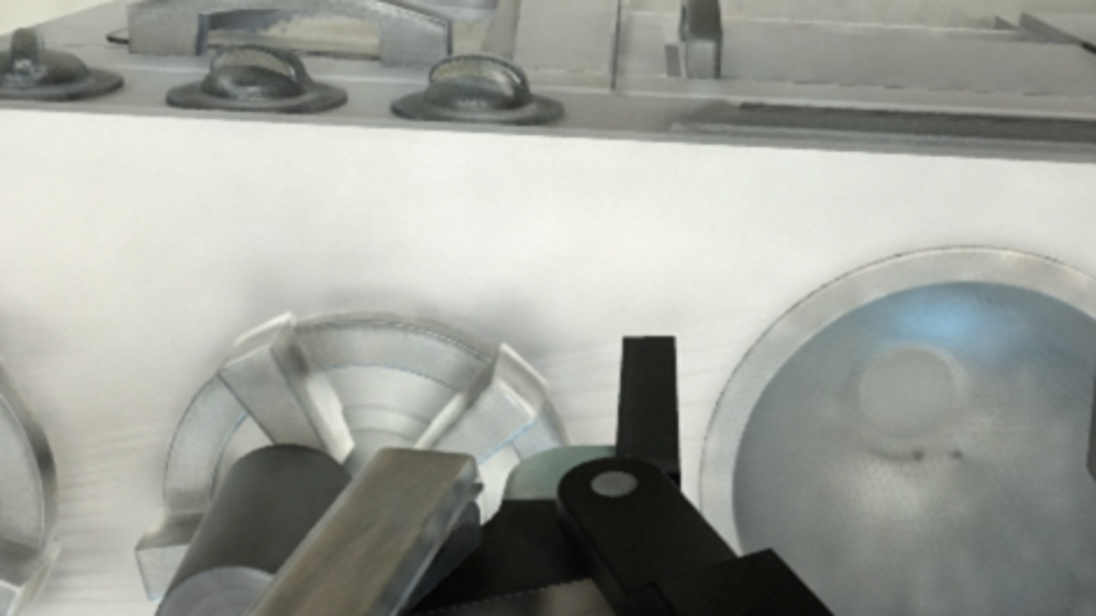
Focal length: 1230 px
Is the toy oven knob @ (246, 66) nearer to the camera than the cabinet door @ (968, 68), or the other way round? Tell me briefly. Looks like the toy oven knob.
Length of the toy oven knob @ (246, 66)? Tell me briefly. Maybe 31 mm.
